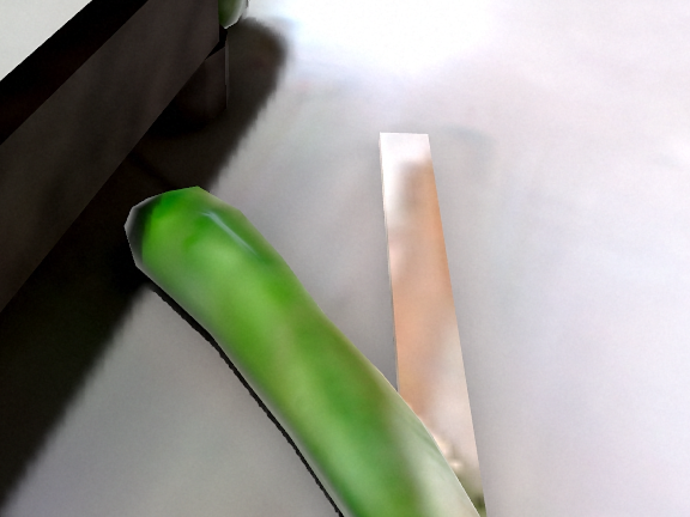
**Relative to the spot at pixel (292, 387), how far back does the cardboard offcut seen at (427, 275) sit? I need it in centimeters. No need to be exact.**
3

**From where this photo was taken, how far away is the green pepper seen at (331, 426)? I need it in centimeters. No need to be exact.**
12

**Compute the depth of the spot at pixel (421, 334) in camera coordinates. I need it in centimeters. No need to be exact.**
14

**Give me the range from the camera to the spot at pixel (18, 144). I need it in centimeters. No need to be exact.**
12

